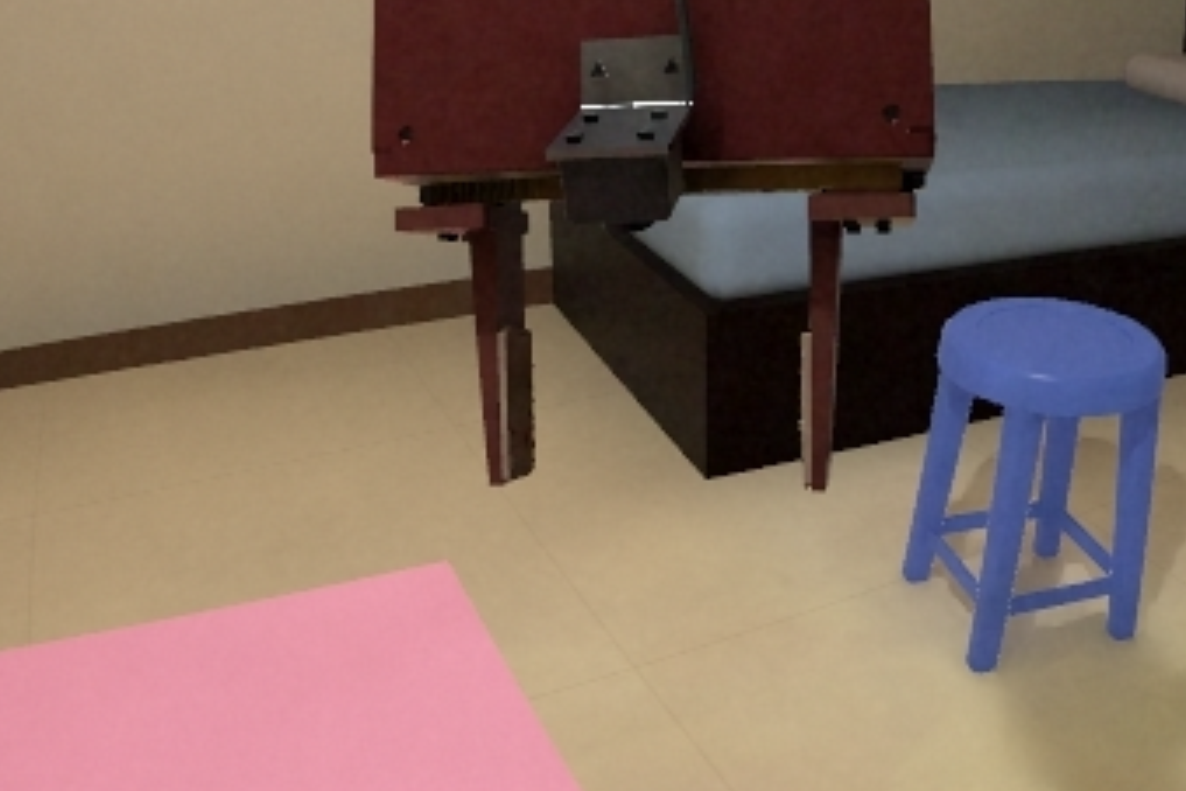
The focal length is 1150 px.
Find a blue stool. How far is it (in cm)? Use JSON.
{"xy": [1117, 372], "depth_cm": 131.4}
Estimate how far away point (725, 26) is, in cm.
26.8
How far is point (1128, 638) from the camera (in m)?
1.502
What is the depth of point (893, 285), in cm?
195.9
